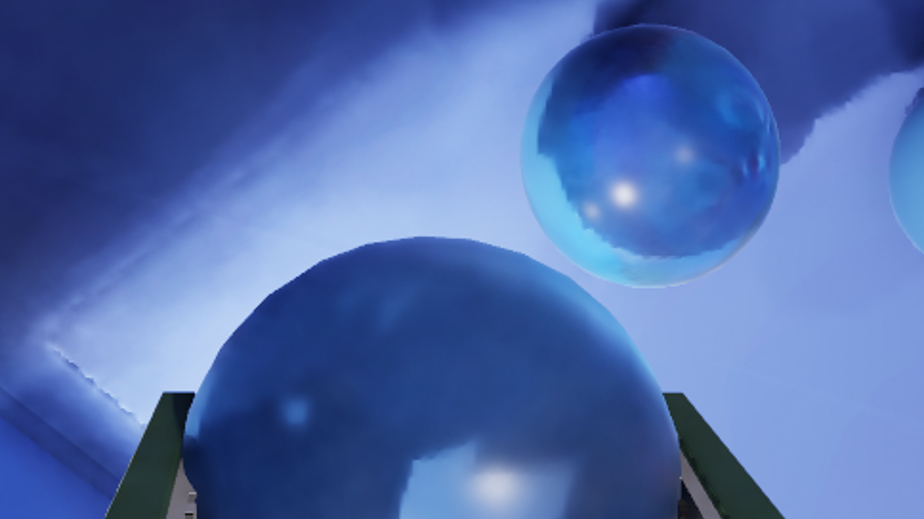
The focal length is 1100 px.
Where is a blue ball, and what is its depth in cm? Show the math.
Location: (692, 176)
Edge pixels: (650, 24), (650, 287)
Size in pixels = 287 - 24 = 263 px
Real size ~ 6.4 cm
Distance = focal length * real size / size in pixels = 1100 * 6.4 / 263 = 26.8 cm
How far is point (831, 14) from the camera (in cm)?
29.5
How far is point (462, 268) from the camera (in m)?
0.131
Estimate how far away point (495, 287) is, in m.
0.128
